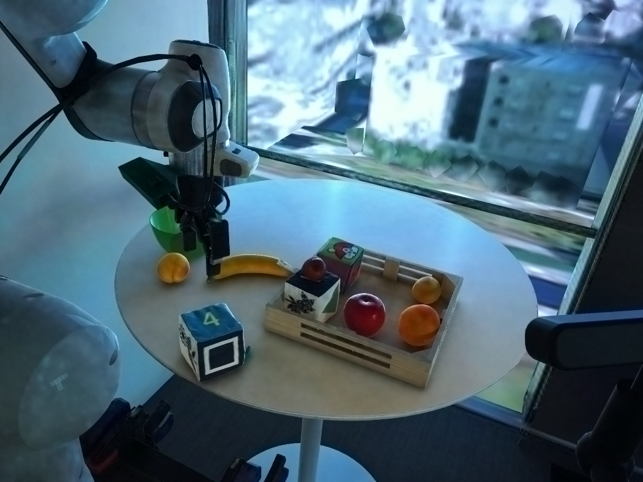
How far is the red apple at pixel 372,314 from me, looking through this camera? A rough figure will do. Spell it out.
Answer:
eighty-four centimetres
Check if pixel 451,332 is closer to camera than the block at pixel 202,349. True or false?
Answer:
false
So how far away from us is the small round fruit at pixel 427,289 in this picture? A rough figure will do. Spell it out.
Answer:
ninety-seven centimetres
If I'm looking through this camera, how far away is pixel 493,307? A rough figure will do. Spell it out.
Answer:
one hundred centimetres
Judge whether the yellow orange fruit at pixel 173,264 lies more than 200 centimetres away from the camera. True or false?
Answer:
false
